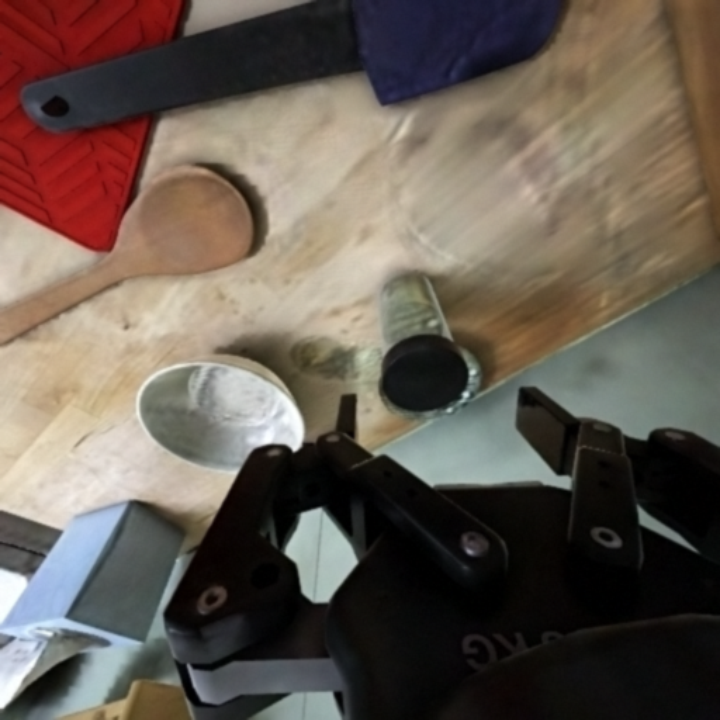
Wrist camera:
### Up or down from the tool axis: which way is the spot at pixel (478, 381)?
down

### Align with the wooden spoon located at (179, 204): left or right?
left

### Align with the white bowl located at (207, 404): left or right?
left

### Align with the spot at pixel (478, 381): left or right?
right

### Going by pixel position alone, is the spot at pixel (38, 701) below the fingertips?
yes

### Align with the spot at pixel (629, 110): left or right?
right

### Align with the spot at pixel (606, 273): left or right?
right

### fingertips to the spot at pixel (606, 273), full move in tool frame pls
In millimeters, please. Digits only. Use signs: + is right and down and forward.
[163, -52, 130]

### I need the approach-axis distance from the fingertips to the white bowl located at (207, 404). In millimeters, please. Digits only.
163

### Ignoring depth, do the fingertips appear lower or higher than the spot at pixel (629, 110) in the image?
lower

